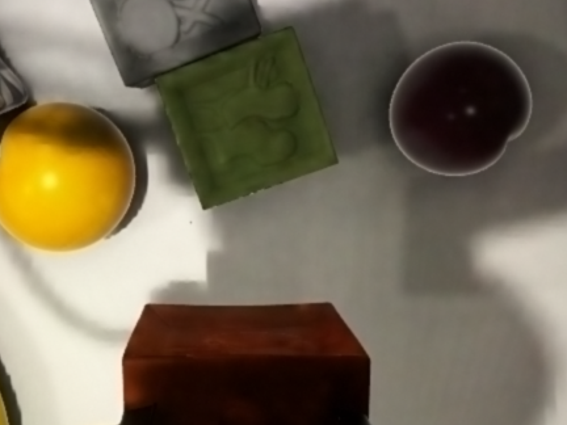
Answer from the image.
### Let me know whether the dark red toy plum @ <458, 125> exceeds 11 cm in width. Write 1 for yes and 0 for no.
0

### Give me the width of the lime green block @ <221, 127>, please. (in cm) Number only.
5.4

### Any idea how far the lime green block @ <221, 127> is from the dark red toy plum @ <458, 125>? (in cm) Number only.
8.9

